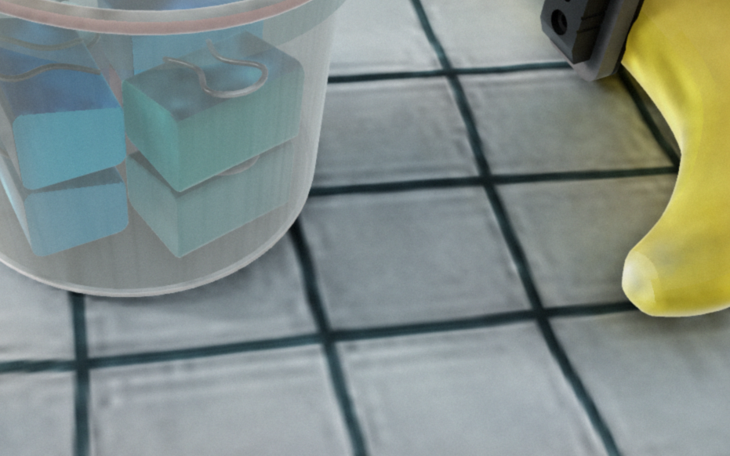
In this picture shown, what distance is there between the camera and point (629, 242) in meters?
0.23

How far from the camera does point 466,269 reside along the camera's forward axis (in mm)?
214

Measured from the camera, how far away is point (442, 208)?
0.23 metres

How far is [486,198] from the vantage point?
0.751 feet

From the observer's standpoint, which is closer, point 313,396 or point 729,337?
point 313,396

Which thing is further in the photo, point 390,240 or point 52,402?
point 390,240

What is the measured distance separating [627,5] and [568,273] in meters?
0.07

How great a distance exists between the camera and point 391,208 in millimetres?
223

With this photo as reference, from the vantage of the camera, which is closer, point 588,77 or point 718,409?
point 718,409

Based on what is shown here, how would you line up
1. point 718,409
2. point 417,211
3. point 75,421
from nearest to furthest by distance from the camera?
point 75,421 < point 718,409 < point 417,211

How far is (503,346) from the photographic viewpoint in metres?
0.20

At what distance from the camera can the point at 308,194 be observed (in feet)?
0.73

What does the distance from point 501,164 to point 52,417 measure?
4.59 inches

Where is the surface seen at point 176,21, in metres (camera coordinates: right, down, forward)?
(-0.026, -0.029, 0.138)

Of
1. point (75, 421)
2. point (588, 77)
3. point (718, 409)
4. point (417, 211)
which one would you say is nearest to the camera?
point (75, 421)

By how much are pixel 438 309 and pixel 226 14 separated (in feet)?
0.29

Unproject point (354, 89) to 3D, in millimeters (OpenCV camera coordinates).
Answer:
(-3, -34, 248)

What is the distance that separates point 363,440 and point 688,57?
0.12 metres

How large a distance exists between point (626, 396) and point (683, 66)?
7.9 centimetres

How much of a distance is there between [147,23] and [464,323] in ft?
0.32

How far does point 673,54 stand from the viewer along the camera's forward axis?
23.2 cm

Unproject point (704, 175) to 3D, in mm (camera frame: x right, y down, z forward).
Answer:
(69, -11, 205)

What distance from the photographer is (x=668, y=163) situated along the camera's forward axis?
0.24m
